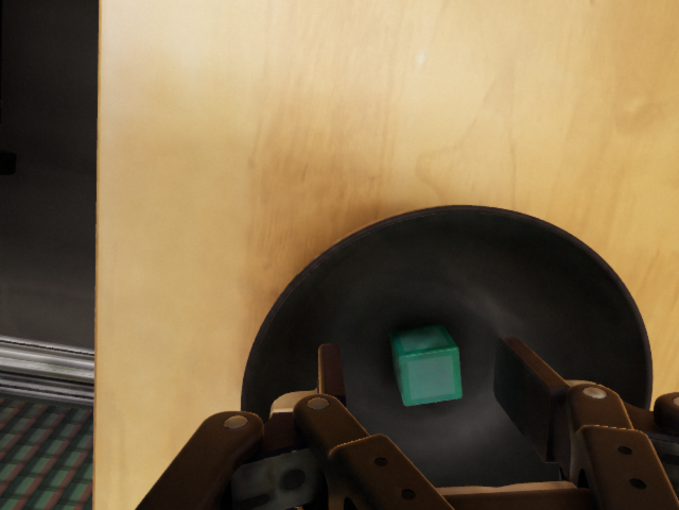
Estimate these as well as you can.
how far between the surface at column 181, row 72 and the green block near column 415, row 371
Measure in centimetres. Round it. Number only.
18

How far into the scene is the green block near column 415, row 371, counting from the camera, in centimetres? Round it. Number only.
23

What distance is the surface at column 181, row 72 from the camera at, in centimetres? Round it. Number only.
23

The surface at column 249, row 480 — depth, in centimetres? Round it. Number only.
10

camera to the surface at column 310, row 41 distance pls
Measure in centimetres. Round it. Number only.
23

What is the Euclidean distance between the surface at column 249, row 480 and the surface at column 509, row 352, in centimetres? Round it. Number only.
9

